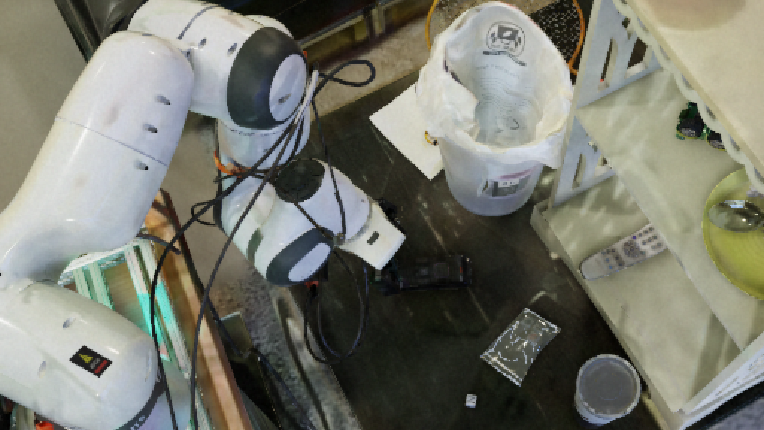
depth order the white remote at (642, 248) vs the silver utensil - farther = the white remote
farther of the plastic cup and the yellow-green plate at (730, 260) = the plastic cup
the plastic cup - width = 0.09 m
